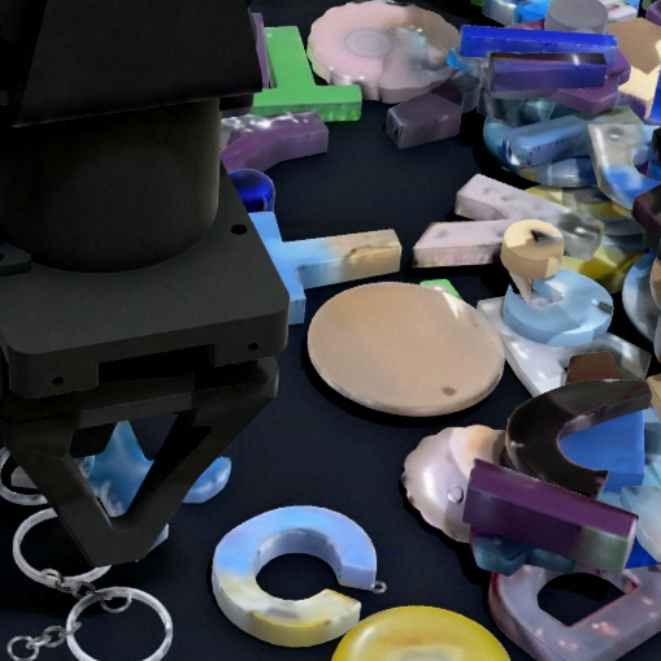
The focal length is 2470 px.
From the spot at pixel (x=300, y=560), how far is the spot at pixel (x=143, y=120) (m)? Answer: 0.181 m
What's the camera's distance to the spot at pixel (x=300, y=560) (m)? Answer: 0.678 m
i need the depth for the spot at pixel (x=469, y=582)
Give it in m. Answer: 0.676 m
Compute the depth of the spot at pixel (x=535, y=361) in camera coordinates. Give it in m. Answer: 0.736 m
